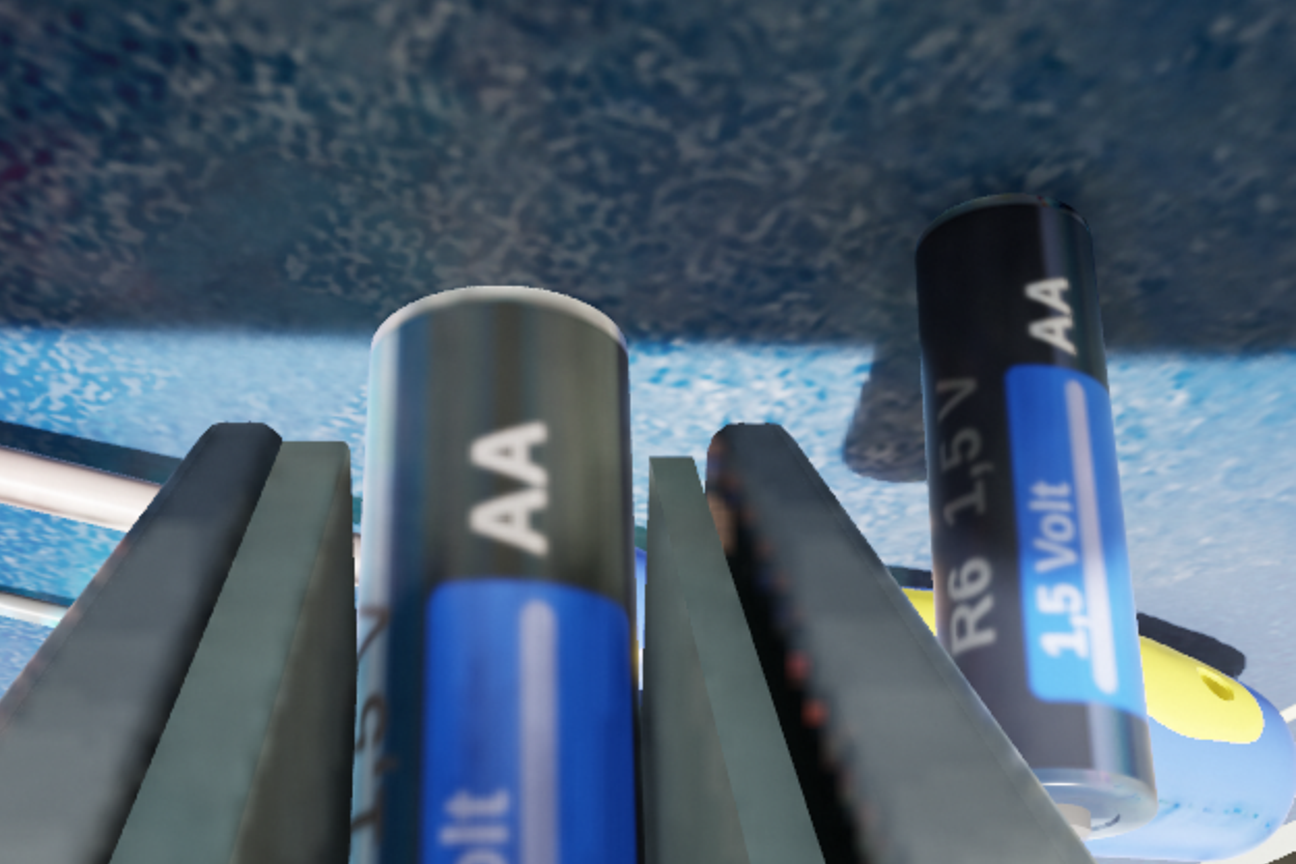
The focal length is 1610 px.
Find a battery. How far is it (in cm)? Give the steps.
Pixel: (1029, 543)
Edges: (931, 531), (1123, 508)
Size in pixels = √((1123 - 931)² + (531 - 508)²) = 193 px
True size ≈ 1.4 cm
Depth = focal length · true size / size in pixels = 1610 · 1.4 / 193 = 11.7 cm
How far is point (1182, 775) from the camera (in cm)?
18.5
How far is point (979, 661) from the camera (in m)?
0.112
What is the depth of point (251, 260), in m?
0.143
